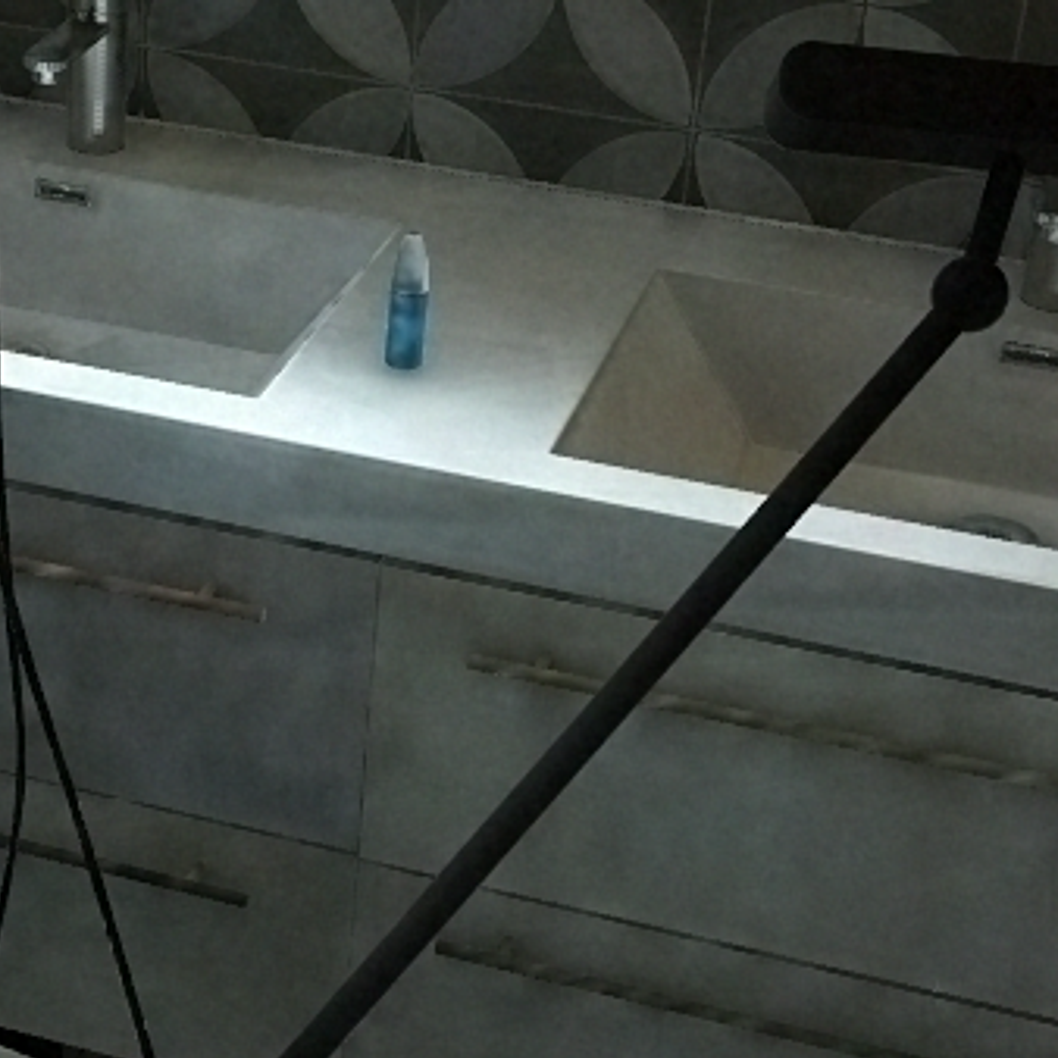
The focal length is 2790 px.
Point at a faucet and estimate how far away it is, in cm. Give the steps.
Pixel: (89, 64)
Endpoints: (71, 149), (76, 13)
Size in pixels = sqrt((76 - 71)^2 + (149 - 13)^2) = 136 px
Physical size ≈ 11.1 cm
Depth = focal length * physical size / size in pixels = 2790 * 11.1 / 136 = 227.7 cm
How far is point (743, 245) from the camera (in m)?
2.09
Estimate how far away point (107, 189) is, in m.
2.18
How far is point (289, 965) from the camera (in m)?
2.00
